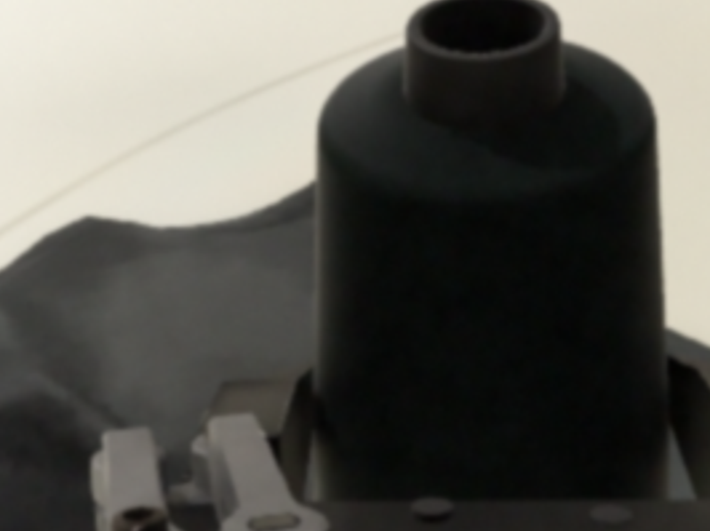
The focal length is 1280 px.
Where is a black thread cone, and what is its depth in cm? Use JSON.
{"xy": [511, 142], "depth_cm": 17.7}
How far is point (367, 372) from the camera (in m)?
0.20
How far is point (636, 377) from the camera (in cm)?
19.8
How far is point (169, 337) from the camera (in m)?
0.46
